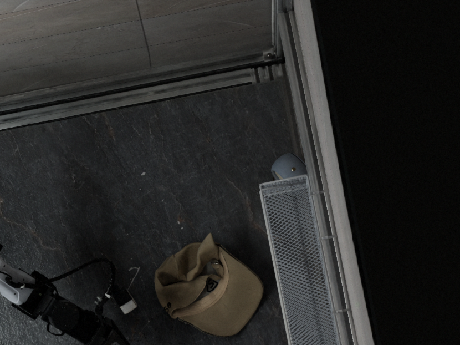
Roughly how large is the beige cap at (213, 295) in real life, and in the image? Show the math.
True size ≈ 22.0 cm
Edge pixels: (170, 256), (245, 325)
Size in the image = √((245 - 170)² + (325 - 256)²) = 102 px
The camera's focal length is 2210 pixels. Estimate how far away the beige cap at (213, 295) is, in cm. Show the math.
Distance from the camera = focal length × true size / size in the image = 2210 × 22.0 / 102 = 476.7 cm
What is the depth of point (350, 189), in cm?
382.9
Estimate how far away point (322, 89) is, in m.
3.891
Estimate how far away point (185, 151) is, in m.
4.781
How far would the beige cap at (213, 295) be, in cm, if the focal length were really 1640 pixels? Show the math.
Distance from the camera = focal length × true size / size in the image = 1640 × 22.0 / 102 = 353.7 cm
